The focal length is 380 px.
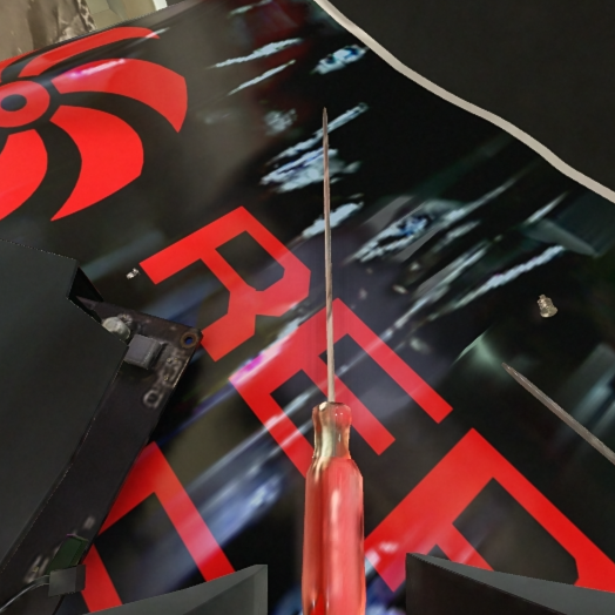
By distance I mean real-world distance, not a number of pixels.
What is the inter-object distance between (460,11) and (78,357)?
0.31 meters

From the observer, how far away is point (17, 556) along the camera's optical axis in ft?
0.33

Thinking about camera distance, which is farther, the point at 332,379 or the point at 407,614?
the point at 332,379

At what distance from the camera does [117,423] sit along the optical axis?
0.388ft

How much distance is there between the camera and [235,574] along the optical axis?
0.07 meters

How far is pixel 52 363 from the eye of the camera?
0.09 metres

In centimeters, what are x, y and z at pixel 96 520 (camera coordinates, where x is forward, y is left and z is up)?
(10.4, 5.7, -5.8)

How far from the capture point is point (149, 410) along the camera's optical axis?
120 mm

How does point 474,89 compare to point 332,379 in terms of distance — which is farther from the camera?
point 474,89

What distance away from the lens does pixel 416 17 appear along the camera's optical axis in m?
0.29

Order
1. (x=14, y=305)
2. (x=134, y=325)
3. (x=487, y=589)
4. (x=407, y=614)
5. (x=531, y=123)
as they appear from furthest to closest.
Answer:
(x=531, y=123)
(x=134, y=325)
(x=14, y=305)
(x=407, y=614)
(x=487, y=589)

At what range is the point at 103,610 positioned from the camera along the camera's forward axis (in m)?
0.04

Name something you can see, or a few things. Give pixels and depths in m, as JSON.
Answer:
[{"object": "red handled screwdriver", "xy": [338, 595], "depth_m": 0.085}]

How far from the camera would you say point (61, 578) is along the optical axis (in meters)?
0.08

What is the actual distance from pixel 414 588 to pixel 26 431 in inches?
3.37

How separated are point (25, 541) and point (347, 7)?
40.8 centimetres

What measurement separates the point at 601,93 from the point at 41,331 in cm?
29.8

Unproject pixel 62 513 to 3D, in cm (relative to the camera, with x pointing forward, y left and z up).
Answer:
(10.6, 6.6, -5.7)
